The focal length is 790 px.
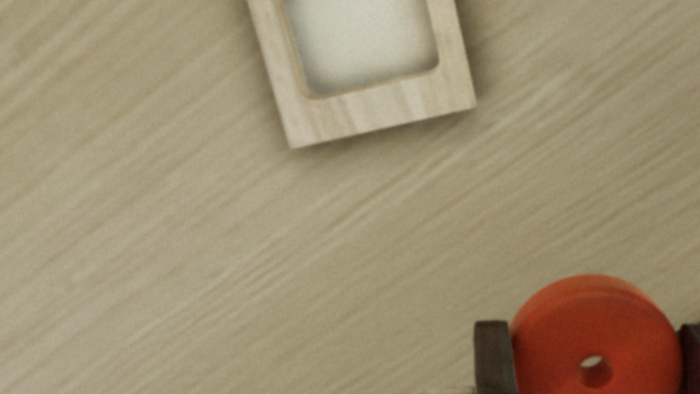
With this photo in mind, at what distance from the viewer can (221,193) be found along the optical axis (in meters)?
0.24

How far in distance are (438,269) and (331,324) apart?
0.126ft

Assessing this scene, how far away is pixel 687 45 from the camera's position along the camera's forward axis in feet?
0.71

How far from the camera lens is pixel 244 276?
0.25 m

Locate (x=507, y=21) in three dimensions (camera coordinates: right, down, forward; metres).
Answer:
(0.045, -0.050, 0.221)

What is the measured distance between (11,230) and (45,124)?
3.6 centimetres

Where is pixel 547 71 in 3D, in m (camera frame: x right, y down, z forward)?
(0.057, -0.036, 0.223)

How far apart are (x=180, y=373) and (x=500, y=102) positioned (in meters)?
0.13

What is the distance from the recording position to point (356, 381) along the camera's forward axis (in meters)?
0.26

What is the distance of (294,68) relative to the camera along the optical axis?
22.0 cm

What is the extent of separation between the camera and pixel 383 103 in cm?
21.7

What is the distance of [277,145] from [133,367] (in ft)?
0.29

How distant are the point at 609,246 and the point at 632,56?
0.189 feet

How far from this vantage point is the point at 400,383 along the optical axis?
0.25 metres

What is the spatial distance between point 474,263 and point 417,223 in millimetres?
22

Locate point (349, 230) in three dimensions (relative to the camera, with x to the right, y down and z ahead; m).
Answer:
(0.000, 0.010, 0.243)

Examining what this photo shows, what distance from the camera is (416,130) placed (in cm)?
23.3

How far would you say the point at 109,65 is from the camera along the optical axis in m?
0.24
